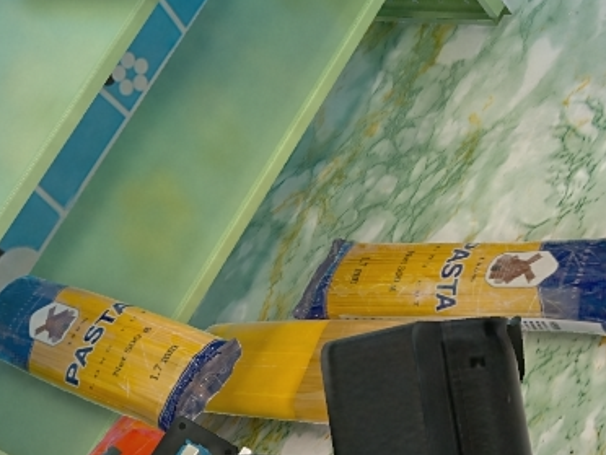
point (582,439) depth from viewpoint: 0.73 m
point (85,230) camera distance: 0.96 m
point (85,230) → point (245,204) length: 0.17 m
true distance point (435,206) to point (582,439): 0.25 m
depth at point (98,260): 0.93 m
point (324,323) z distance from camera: 0.88 m
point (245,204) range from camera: 0.85 m
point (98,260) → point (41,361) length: 0.11 m
